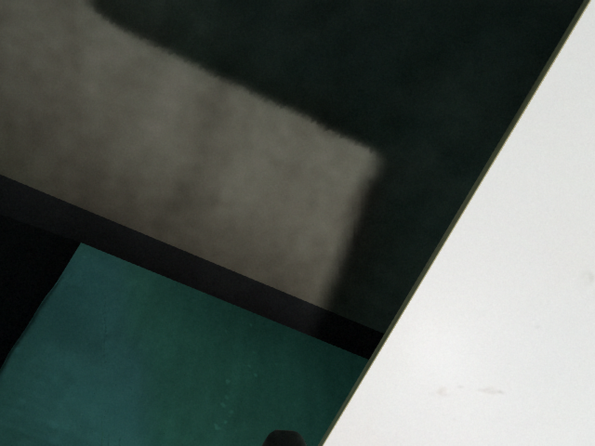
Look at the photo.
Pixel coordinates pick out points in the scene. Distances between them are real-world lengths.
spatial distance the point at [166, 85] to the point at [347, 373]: 50.7 centimeters
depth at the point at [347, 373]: 115.9 centimeters
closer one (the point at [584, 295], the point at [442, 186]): the point at [584, 295]
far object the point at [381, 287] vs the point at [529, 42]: the point at [381, 287]
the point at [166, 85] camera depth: 103.5 centimeters
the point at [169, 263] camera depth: 115.0 centimeters
